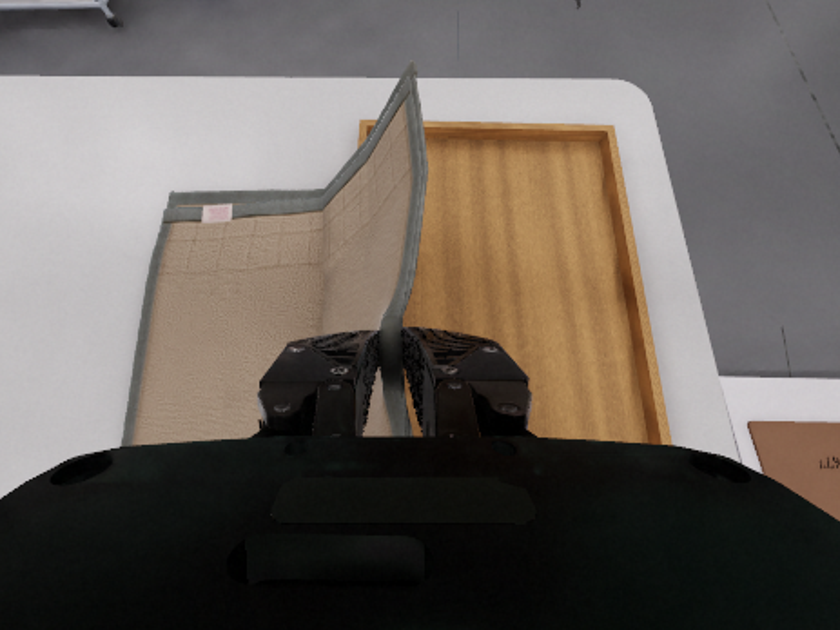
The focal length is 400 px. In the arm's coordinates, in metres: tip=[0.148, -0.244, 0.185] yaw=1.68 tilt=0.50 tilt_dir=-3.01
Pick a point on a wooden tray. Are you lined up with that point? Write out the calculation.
Wooden tray: pixel (554, 135)
Spot straight below the gripper: (391, 382)
Gap right in the image ≈ 0.168 m
Gap up in the image ≈ 0.250 m
Image right, in the arm's axes = (cos(yaw), sin(yaw)) = (cos(1.68), sin(1.68)) = (-0.109, 0.994)
Image up, in the arm's axes = (-sin(yaw), cos(yaw)) = (-0.994, -0.109)
Move = gap right * image right + gap up * image up = 0.168 * (-0.109, 0.994) + 0.250 * (-0.994, -0.109) = (-0.267, 0.140) m
Goal = tip + move = (0.148, -0.244) + (-0.267, 0.140) = (-0.119, -0.104) m
Distance to move = sqrt((-0.267)^2 + 0.140^2) = 0.301 m
Lined up (within 0.02 m)? 0.301 >= 0.02, so no
